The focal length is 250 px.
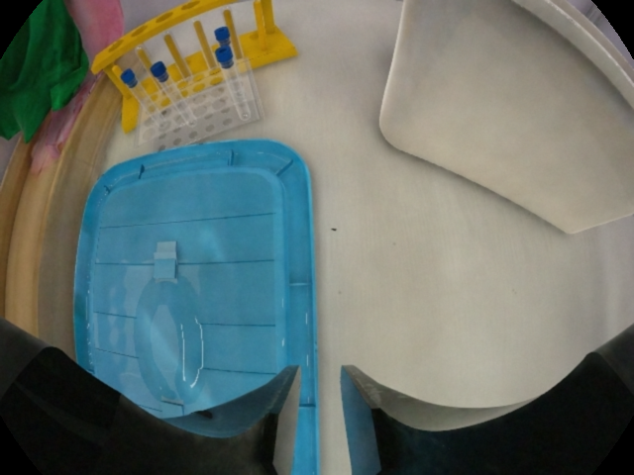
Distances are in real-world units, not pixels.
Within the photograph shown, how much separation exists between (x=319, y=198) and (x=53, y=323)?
29.4cm

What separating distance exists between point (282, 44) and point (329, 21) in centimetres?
11.5

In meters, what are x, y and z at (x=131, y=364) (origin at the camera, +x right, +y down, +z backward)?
(-0.164, 0.112, -0.158)

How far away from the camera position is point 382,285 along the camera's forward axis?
188 mm

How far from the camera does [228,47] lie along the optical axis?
0.142 metres

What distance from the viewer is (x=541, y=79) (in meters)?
0.077

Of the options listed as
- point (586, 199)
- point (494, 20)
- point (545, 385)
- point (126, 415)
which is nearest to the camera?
point (126, 415)

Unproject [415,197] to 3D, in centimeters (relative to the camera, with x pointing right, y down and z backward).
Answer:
(8.6, -3.5, -20.6)

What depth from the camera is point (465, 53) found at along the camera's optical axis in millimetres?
93

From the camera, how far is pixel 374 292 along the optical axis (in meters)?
0.186

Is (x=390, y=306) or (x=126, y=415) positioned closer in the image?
(x=126, y=415)

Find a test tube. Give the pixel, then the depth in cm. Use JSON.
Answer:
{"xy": [183, 63], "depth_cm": 20.2}

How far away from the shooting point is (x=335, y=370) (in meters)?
0.171

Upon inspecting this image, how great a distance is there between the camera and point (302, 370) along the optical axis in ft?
0.555

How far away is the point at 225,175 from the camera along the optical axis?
0.637 ft

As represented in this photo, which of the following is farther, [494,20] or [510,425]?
[494,20]

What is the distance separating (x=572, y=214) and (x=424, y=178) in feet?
0.561

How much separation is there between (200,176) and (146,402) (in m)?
0.208

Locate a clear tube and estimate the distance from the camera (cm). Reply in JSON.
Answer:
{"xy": [140, 95], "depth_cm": 17.0}
